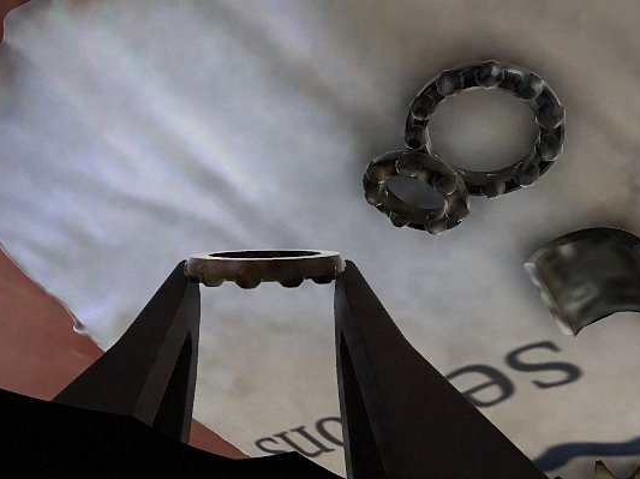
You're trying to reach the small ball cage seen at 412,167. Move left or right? right
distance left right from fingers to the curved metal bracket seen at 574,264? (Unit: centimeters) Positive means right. 7.3
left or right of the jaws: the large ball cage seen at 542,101 right
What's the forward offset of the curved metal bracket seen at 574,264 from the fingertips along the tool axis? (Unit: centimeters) 0.9
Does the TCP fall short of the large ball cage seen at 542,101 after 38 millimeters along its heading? No.
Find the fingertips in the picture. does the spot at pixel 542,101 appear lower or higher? Higher.
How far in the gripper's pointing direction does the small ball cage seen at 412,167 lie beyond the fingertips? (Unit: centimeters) 1.4
